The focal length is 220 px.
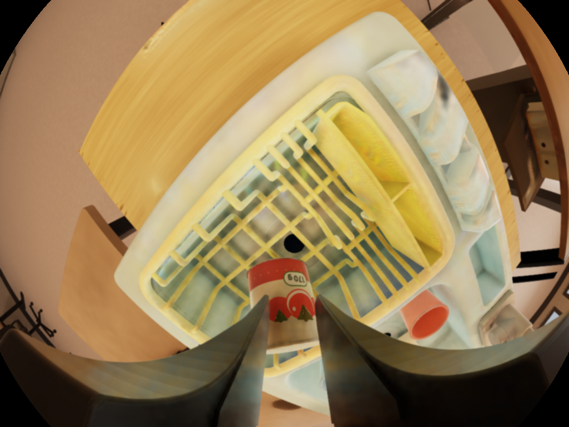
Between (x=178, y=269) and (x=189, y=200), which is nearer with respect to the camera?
(x=189, y=200)

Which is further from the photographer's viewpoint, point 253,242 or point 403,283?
point 253,242

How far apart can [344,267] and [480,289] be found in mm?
159

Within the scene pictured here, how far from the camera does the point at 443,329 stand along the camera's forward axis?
216 mm

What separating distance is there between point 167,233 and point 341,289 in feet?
0.46

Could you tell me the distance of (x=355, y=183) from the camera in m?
0.12

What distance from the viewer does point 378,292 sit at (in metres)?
0.13

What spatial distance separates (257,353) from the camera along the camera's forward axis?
6.9 centimetres

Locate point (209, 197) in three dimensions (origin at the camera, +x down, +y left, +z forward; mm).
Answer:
(-8, 36, 101)

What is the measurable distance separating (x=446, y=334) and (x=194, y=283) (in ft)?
1.09

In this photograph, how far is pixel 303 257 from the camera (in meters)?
0.17

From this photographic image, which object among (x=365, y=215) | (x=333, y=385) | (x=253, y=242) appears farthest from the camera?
(x=253, y=242)

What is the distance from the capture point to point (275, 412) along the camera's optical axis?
396 millimetres

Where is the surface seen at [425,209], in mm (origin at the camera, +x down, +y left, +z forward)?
(-2, -78, 102)

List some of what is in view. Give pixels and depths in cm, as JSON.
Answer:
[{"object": "yellow dish rack", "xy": [379, 193], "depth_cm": 10.1}]

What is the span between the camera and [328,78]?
3.36 inches

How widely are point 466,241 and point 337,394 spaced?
0.13 m

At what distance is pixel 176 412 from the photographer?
0.051 feet
